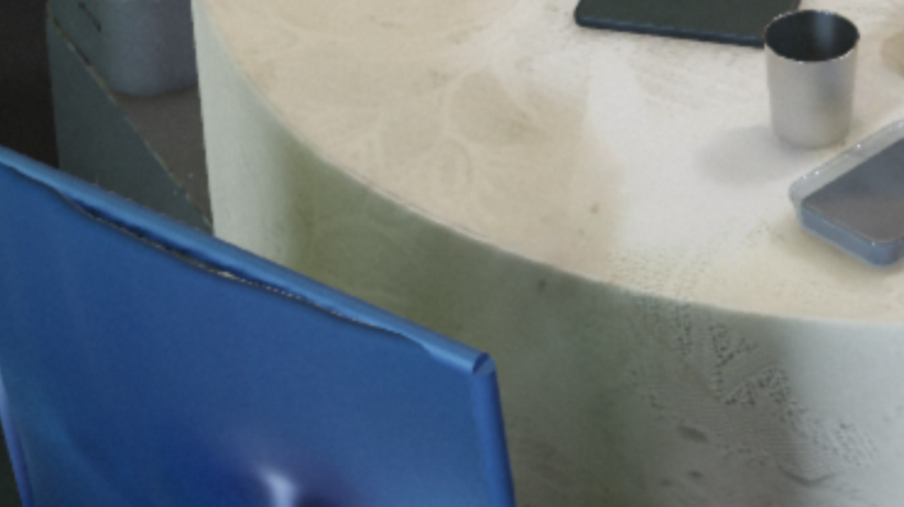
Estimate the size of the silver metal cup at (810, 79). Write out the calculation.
Actual span ≈ 10.3 cm
Edges: (810, 10), (810, 151)
Span in pixels = 151 − 10 = 141 px
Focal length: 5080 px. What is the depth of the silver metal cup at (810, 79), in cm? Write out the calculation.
Distance from the camera = focal length × actual span ÷ span in pixels = 5080 × 10.3 ÷ 141 = 371.1 cm
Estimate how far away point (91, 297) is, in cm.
326.2
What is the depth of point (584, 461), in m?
3.635
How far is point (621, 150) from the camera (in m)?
3.684
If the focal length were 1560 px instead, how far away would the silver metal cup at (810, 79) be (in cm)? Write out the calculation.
Distance from the camera = focal length × actual span ÷ span in pixels = 1560 × 10.3 ÷ 141 = 114.0 cm
